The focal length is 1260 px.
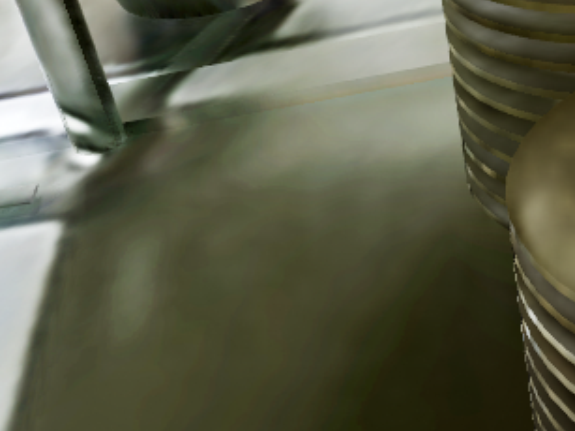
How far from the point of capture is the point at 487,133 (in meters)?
0.399

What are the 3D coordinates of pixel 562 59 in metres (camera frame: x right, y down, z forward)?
(0.078, -0.044, 0.353)

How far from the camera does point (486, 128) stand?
15.86 inches

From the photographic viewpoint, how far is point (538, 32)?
35.0 cm

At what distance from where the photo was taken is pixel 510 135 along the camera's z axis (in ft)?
1.244

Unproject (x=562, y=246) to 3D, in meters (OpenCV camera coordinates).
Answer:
(0.059, 0.007, 0.264)

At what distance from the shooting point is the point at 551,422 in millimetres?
293

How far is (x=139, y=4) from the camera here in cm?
66.4

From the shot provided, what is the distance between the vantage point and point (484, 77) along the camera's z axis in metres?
0.378

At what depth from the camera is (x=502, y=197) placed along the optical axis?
39.8cm

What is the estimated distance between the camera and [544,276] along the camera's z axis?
0.258 meters
